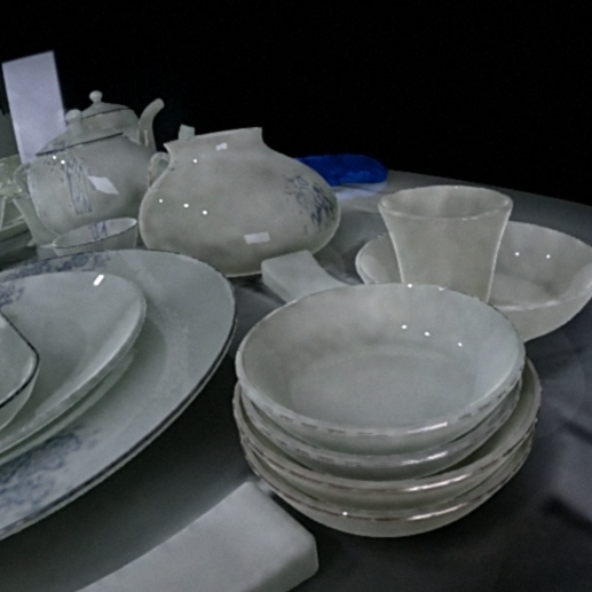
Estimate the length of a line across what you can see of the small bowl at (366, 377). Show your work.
Real size ≈ 6.7 cm
Opposite edges: (235, 369), (521, 369)
Size in the image = 521 - 235 = 286 px
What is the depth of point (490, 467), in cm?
9.0
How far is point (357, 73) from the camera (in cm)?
59.7
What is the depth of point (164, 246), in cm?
30.5
